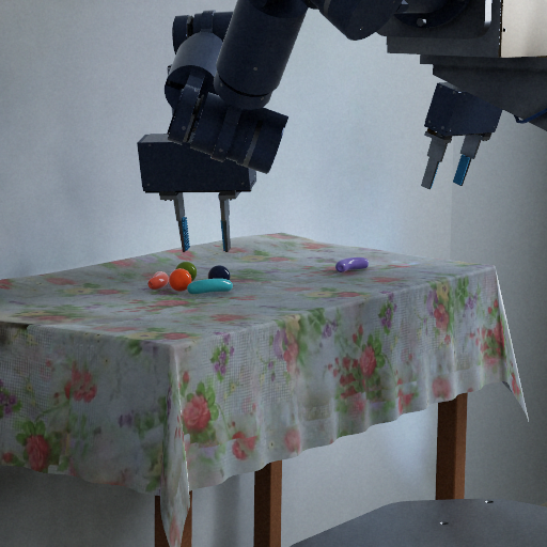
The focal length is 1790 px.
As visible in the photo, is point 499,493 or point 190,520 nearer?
point 190,520

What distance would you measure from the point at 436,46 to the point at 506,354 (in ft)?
2.526

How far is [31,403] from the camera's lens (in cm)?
230.8

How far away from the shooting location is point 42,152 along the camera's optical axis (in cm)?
261.8

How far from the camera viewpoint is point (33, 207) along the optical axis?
2.615 m

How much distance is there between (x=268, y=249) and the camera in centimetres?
293.8

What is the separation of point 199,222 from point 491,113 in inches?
20.13

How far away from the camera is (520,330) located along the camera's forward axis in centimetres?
396.0

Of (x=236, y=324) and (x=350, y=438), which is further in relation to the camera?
(x=350, y=438)

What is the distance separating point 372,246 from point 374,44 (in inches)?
15.06

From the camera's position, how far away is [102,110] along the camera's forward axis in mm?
2719

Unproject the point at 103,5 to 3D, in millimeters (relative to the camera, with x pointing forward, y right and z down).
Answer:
(2696, -257, -404)

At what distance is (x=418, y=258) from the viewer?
2.904 metres

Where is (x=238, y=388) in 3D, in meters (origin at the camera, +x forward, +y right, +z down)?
(2.286, -0.044, 0.147)

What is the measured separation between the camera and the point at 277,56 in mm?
2119

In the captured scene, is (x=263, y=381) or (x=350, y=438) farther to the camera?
(x=350, y=438)

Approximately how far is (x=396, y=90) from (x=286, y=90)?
1.220 feet
